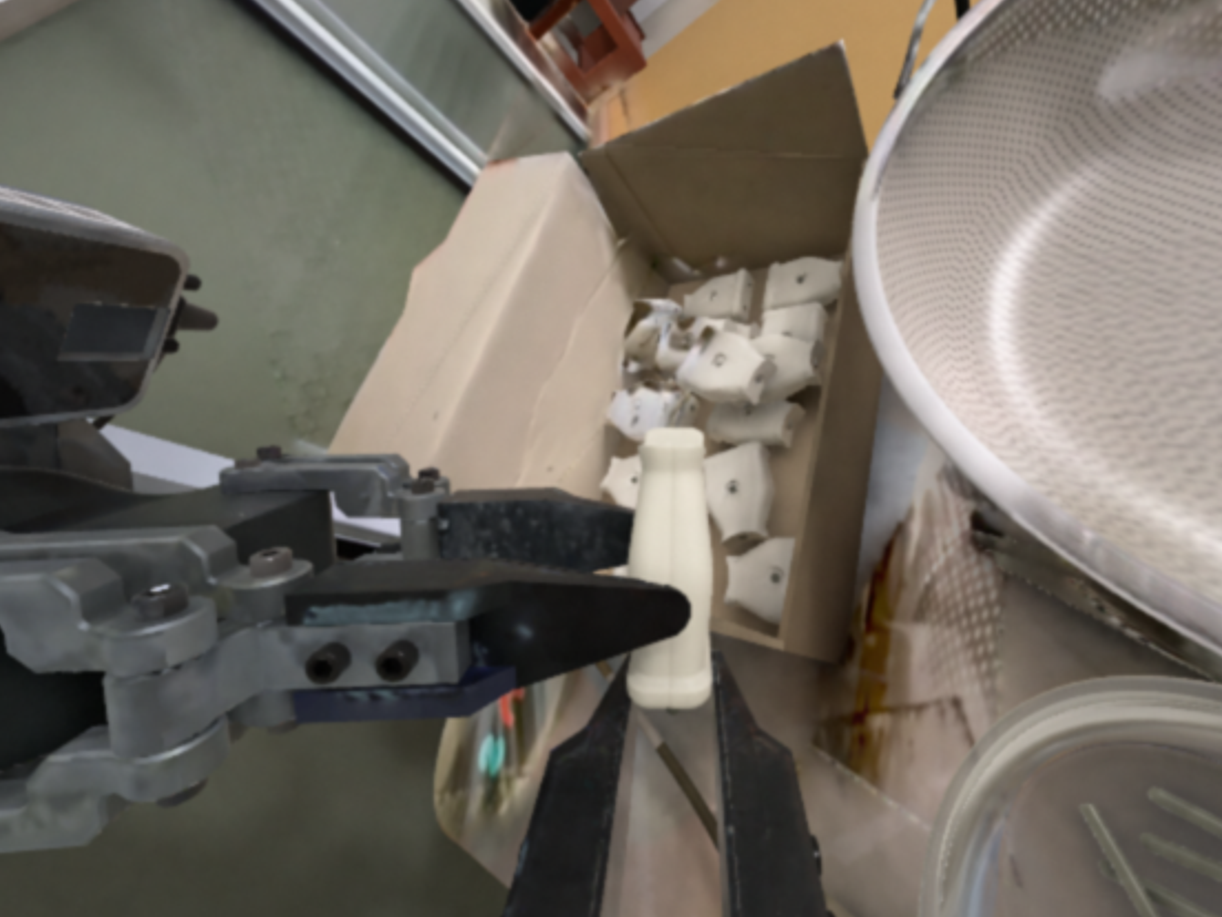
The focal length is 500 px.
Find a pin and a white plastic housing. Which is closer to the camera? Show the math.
Pin: pixel (1150, 887), depth ≈ 13.0 cm
White plastic housing: pixel (671, 497), depth ≈ 9.1 cm
Compare the depths: 9.1 < 13.0
Closer to the camera: white plastic housing
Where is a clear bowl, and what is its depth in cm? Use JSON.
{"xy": [1167, 734], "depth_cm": 12.6}
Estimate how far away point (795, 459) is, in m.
0.25
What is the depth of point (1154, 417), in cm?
17.2
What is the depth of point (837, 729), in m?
0.19
